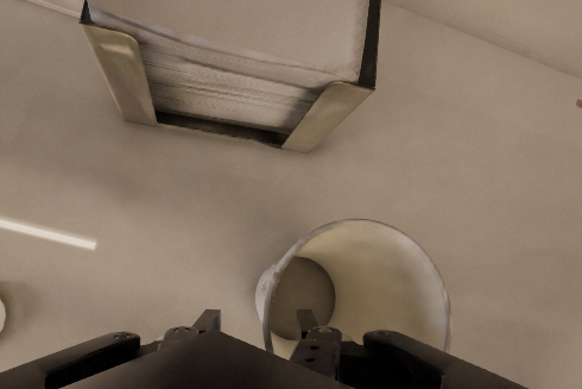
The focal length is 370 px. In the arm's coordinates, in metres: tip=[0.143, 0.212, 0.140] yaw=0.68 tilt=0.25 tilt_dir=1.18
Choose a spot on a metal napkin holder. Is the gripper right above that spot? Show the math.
Metal napkin holder: pixel (328, 106)
Where the gripper would land: (238, 308)
Error right in the picture ≈ 0.039 m
Error up in the picture ≈ 0.118 m
Picture right, in the arm's axes = (cos(yaw), sin(yaw)) = (cos(0.68), sin(0.68)) = (0.778, 0.629)
Picture up, in the arm's axes = (-sin(yaw), cos(yaw)) = (-0.629, 0.778)
Move = error right · picture right + error up · picture up = 0.039 · (0.778, 0.629) + 0.118 · (-0.629, 0.778) = (-0.044, 0.116) m
Target = tip + move = (0.143, 0.212) + (-0.044, 0.116) = (0.099, 0.328) m
Length of the move = √((-0.044)² + 0.116²) = 0.124 m
Lined up (within 0.02 m)? 0.124 ≥ 0.02, so no
